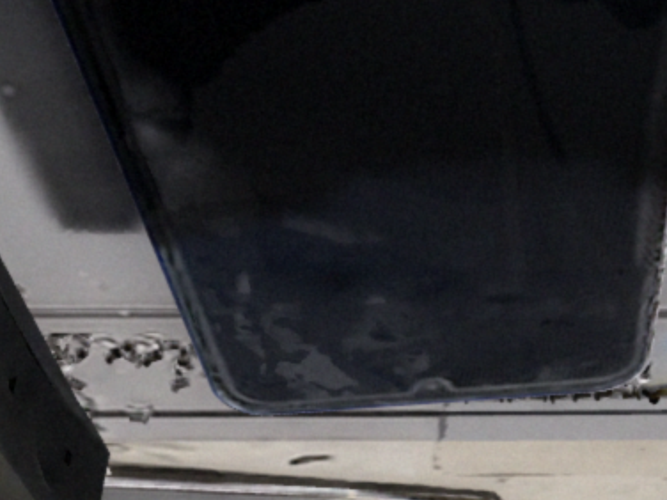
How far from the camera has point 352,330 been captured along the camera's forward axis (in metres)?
0.158

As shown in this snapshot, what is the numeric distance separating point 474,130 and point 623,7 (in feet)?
0.081

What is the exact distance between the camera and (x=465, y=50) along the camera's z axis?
11.6cm

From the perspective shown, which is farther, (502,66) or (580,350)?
(580,350)

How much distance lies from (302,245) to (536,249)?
35mm

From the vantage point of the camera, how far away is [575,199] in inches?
5.31

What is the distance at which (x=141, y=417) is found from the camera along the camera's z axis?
0.643 ft

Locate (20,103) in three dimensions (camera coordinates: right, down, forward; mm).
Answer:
(-45, -21, 140)

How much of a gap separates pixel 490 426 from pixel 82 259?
8.9cm

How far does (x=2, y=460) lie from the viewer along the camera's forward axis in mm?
95

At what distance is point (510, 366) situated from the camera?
0.541ft

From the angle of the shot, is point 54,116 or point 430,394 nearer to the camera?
point 54,116

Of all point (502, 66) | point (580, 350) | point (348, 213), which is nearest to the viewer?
point (502, 66)

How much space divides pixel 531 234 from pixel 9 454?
75mm

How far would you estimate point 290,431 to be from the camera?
20.3cm

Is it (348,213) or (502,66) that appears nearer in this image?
(502,66)

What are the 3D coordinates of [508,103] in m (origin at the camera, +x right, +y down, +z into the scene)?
(0.022, -0.019, 0.122)

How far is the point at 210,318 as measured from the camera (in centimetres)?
15.6

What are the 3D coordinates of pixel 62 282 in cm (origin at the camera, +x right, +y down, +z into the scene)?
(-4.6, 0.6, 17.0)

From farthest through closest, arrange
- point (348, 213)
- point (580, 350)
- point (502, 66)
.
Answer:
point (580, 350) → point (348, 213) → point (502, 66)

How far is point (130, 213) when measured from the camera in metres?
0.156

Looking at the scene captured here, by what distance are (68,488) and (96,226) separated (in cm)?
4.7
